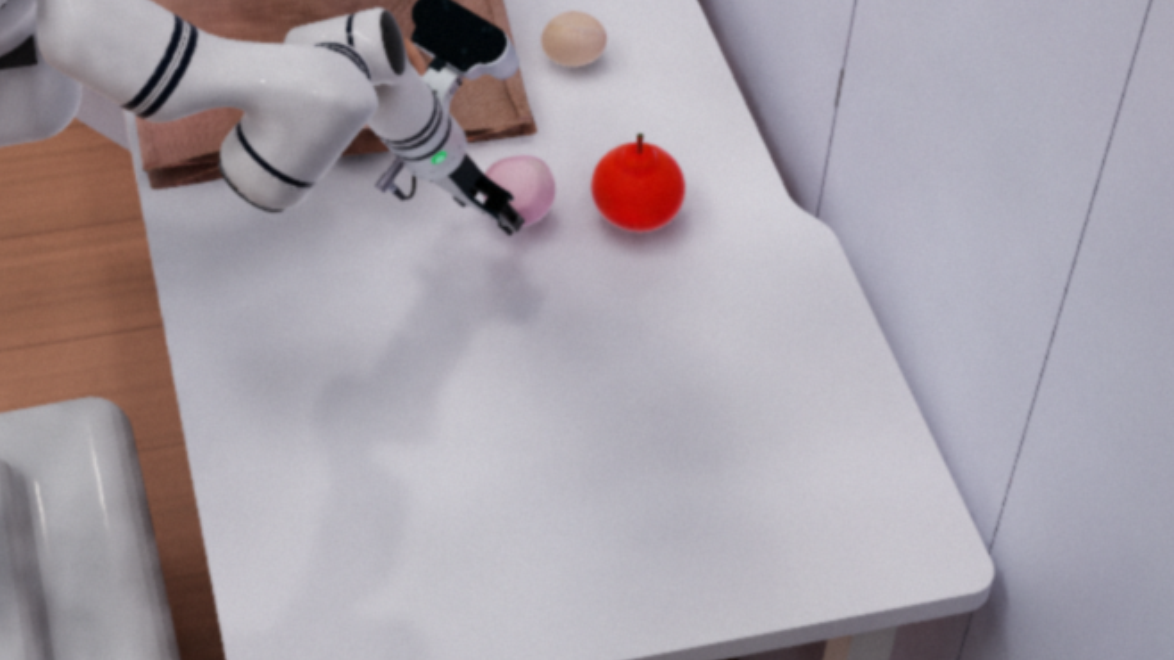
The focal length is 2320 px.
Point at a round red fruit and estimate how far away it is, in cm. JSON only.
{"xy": [644, 172], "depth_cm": 203.9}
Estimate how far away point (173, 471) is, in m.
2.82
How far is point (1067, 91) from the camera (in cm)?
158.6
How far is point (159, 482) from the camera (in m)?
2.81
